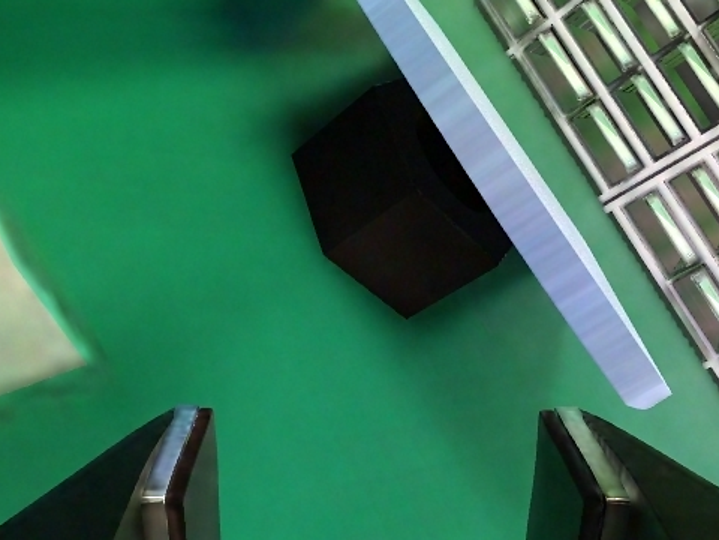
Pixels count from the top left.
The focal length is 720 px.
* **estimated depth of the surface at [605, 192] (centimetres):** 67
* **the surface at [138, 152] distance to camera (centimetres):** 24
* **spatial distance the surface at [692, 270] to the surface at [265, 20] (centimetres):** 45
* **the surface at [348, 536] ↔ the surface at [138, 152] distance (centimetres):** 14
* **dist the surface at [605, 192] to the surface at [292, 285] (centimetres):** 48
* **less depth (the surface at [692, 270] vs the surface at [256, 200]):** surface at [256, 200]
